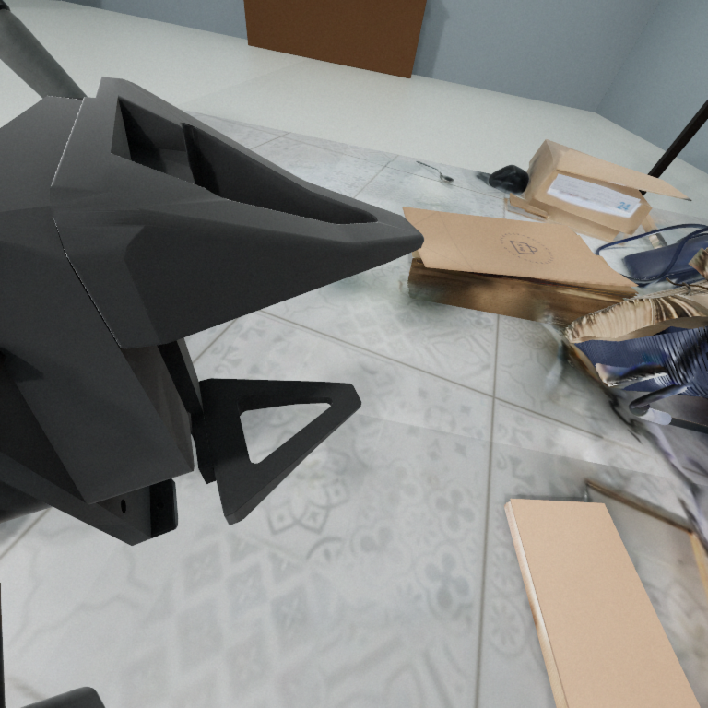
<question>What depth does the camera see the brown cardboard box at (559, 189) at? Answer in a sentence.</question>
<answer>That's 969 millimetres.</answer>
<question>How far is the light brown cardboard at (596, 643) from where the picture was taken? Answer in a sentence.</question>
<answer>I'd estimate 305 millimetres.</answer>
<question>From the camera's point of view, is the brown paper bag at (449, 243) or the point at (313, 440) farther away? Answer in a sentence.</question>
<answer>My answer is the brown paper bag at (449, 243).</answer>
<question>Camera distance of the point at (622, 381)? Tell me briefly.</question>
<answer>Maybe 535 millimetres.</answer>
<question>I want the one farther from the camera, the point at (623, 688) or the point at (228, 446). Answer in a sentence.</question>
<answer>The point at (623, 688), it's more distant.</answer>
